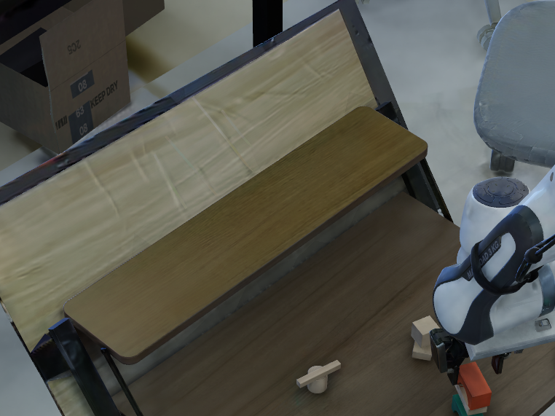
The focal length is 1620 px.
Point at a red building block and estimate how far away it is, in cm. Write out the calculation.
Location: (471, 382)
Edge pixels: (463, 364), (483, 407)
Apparent span = sqrt((483 - 463)^2 + (407 - 364)^2) = 47 px
True span ≈ 6.7 cm
Distance = focal length * true span / apparent span = 1620 * 6.7 / 47 = 230.9 cm
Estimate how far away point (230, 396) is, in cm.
233.7
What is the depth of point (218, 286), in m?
2.302
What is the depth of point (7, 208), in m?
2.229
